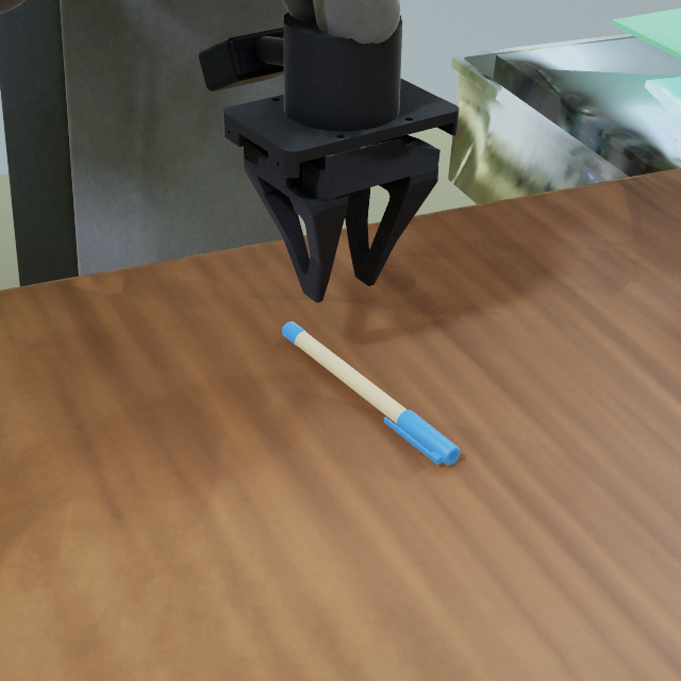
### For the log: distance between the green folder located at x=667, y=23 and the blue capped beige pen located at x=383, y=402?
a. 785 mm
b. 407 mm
a

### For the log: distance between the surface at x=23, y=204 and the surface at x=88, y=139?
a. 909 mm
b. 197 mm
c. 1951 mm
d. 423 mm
b

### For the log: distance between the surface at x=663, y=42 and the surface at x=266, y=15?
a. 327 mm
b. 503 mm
b

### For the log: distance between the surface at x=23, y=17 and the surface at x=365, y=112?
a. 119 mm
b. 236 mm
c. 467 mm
c

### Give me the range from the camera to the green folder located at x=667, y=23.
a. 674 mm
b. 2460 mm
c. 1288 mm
c

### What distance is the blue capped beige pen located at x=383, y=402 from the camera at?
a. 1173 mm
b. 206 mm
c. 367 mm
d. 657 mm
d

